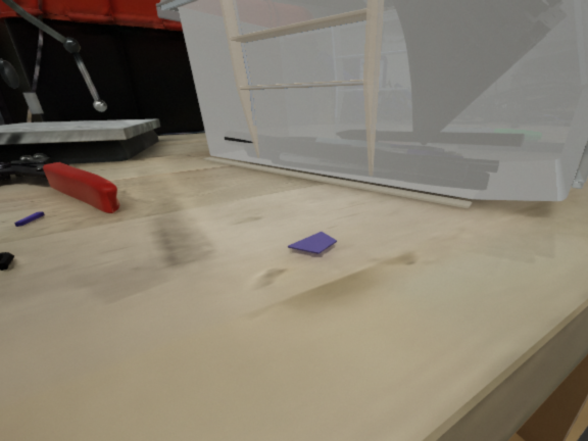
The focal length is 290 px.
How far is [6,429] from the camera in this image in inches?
2.04

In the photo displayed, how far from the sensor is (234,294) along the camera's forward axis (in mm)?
83

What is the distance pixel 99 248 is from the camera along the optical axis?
113 mm

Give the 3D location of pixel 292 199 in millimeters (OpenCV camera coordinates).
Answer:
(0, -12, 160)

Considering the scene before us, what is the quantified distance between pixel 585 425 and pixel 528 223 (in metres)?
1.108

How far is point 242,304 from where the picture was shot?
79mm

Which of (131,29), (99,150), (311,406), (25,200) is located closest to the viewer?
(311,406)

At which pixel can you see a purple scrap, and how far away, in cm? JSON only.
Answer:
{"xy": [314, 244], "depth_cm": 10.4}

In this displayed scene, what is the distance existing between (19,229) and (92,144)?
0.165m

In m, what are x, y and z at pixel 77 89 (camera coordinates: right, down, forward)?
(-0.304, -0.185, 0.422)

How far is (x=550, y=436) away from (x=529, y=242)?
2.361 feet

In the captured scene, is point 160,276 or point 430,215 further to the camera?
point 430,215

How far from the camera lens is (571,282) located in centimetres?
8.1

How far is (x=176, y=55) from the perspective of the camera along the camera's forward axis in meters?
0.459

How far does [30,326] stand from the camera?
0.075 meters

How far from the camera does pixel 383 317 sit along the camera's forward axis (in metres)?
0.071

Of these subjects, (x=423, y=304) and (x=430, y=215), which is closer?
(x=423, y=304)

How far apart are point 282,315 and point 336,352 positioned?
17mm
